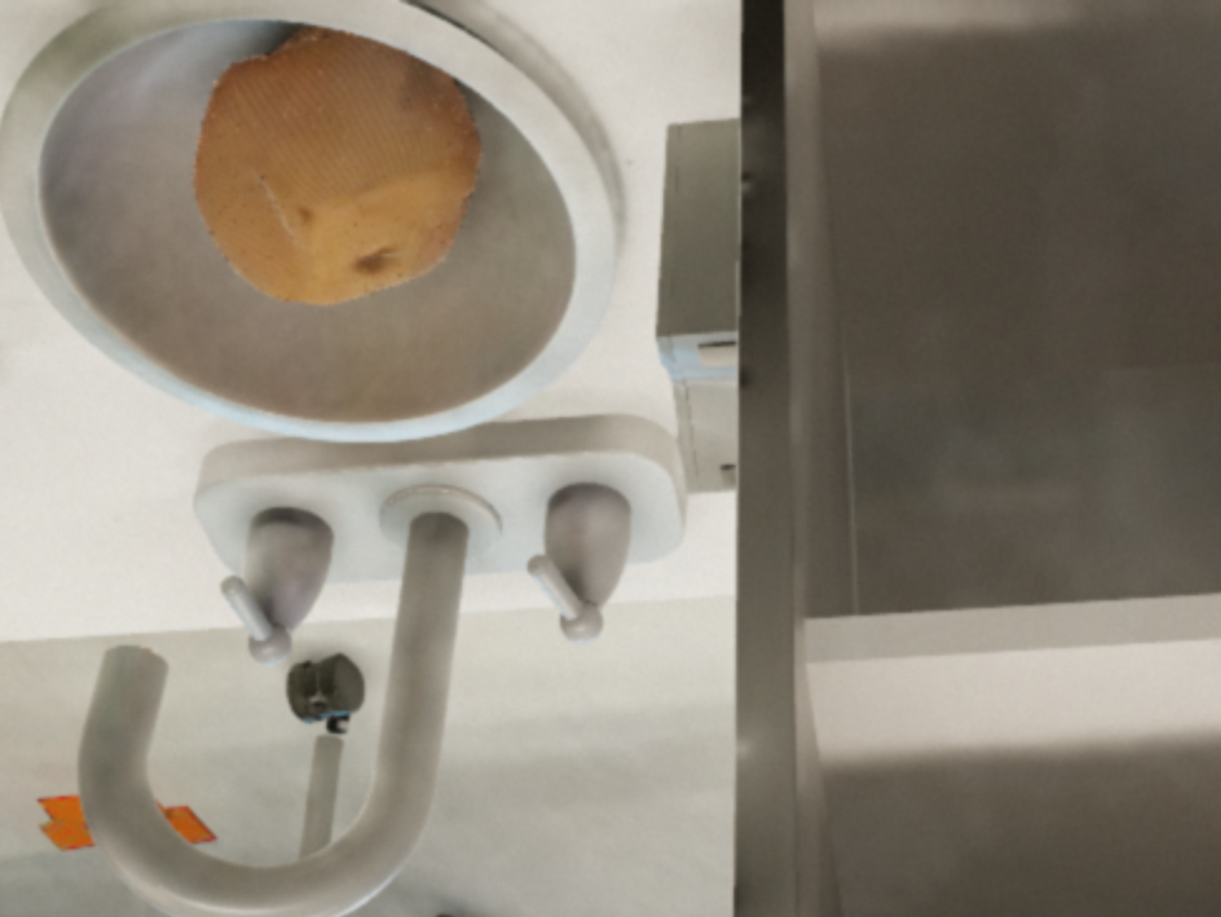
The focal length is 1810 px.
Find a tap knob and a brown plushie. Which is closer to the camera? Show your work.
Tap knob: at (584, 541), depth ≈ 55.8 cm
Brown plushie: at (325, 222), depth ≈ 47.6 cm
Comparison: 47.6 < 55.8
Closer to the camera: brown plushie
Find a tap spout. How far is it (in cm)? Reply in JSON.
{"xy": [157, 860], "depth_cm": 48.6}
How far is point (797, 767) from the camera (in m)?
0.263
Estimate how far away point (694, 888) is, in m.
1.781
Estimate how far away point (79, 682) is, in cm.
149.0
